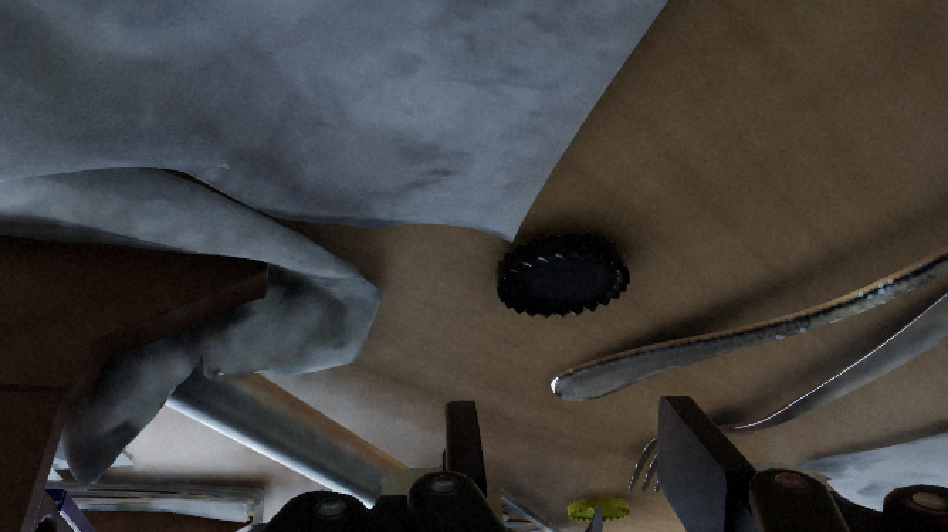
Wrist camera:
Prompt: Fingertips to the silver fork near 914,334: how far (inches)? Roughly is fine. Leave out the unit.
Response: 4

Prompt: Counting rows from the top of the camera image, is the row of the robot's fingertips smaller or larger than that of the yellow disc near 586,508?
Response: smaller

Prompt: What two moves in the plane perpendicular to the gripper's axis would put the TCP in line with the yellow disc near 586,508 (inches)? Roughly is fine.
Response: 2 right / 5 down

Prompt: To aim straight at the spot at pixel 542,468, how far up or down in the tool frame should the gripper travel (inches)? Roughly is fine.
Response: 4 down

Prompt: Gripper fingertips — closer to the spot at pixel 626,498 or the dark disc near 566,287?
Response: dark disc near 566,287

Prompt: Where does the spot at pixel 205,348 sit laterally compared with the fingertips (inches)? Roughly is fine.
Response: 3 left

